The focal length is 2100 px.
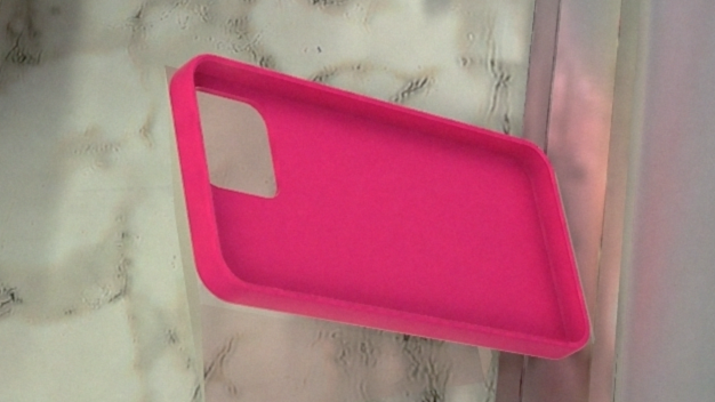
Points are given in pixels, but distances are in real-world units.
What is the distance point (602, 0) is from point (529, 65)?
38 millimetres

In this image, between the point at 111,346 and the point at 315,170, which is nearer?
the point at 315,170

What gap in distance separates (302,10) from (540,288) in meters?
0.132

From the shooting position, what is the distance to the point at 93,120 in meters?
0.694

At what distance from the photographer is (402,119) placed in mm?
646

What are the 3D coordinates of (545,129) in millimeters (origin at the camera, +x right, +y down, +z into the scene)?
(65, -25, 726)

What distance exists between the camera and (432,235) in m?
0.638

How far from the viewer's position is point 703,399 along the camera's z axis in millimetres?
502

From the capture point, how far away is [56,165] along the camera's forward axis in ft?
2.250

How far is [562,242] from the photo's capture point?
0.670 meters

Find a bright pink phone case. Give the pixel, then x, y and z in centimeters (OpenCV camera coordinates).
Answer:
(482, 258), at (3.9, 1.8, 64.9)

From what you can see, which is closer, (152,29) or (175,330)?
(175,330)

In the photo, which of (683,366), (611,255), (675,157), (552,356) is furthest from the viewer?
(611,255)

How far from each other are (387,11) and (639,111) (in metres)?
0.092

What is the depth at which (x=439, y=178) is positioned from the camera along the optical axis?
0.652 metres

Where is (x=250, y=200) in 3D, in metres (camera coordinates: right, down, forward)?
(-0.030, 0.000, 0.591)

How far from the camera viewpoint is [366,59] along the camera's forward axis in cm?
70.9

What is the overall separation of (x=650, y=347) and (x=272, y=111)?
130 millimetres
